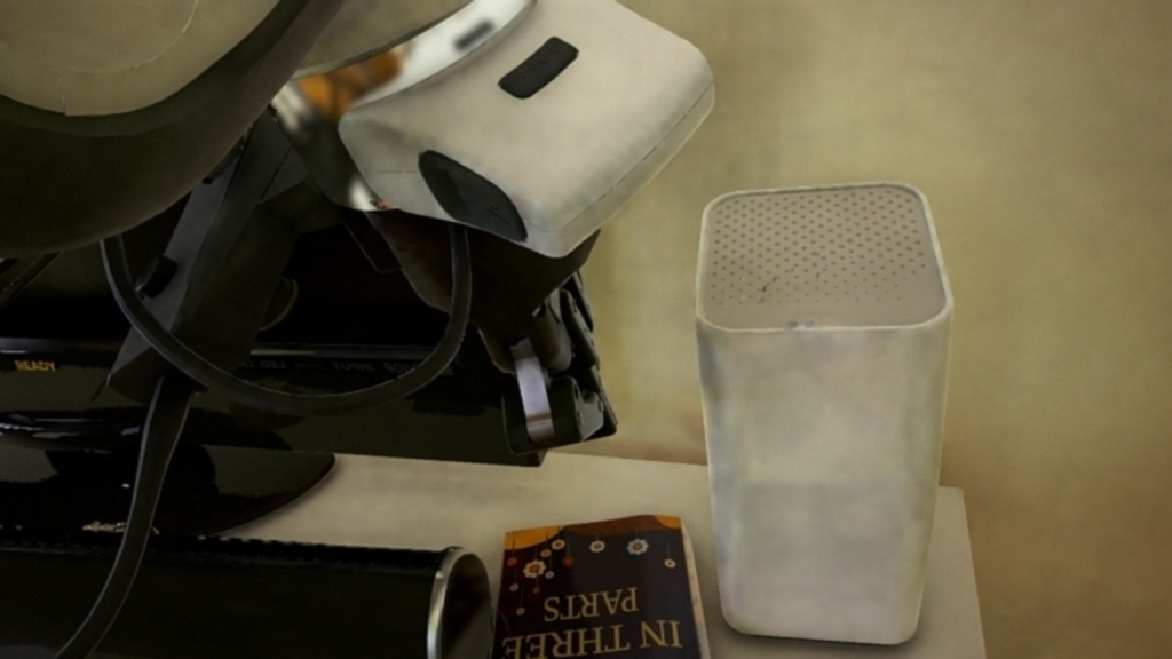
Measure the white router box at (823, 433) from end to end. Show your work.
Real size ≈ 22.7 cm
Edge pixels: (823, 185), (823, 641)
Size in pixels = 641 − 185 = 456 px
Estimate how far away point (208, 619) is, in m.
0.380
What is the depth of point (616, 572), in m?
0.418
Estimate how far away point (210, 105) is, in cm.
12.2
